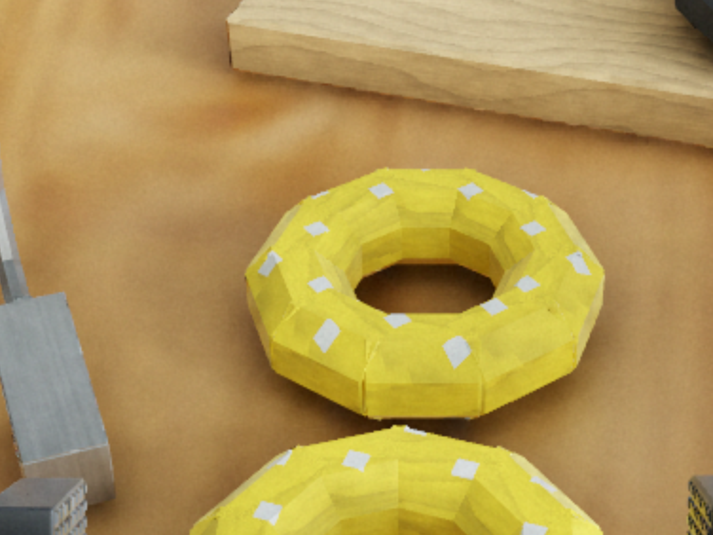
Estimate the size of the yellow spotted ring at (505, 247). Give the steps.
Actual size ≈ 5.5 cm
Edges: (246, 293), (603, 293)
Size in the image = 603 − 246 = 357 px
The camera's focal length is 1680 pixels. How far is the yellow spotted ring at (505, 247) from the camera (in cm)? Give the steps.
Depth = focal length × actual size ÷ size in the image = 1680 × 5.5 ÷ 357 = 25.9 cm
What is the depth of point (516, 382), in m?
0.248
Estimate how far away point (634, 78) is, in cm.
30.8
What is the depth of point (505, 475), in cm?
22.2
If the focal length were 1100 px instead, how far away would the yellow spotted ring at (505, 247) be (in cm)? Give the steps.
Depth = focal length × actual size ÷ size in the image = 1100 × 5.5 ÷ 357 = 16.9 cm
